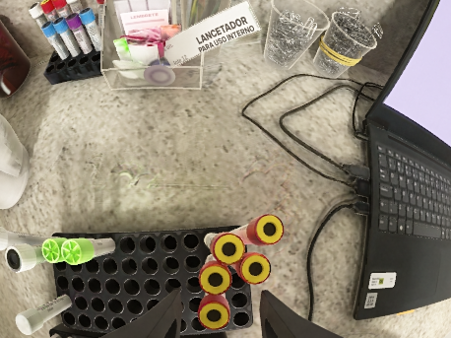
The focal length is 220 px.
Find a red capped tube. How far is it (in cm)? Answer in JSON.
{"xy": [228, 250], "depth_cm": 9.6}
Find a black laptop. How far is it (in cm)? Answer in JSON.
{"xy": [437, 126], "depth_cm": 21.3}
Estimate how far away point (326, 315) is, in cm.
19.3
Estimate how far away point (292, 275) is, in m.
0.200
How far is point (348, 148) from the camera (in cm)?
24.0
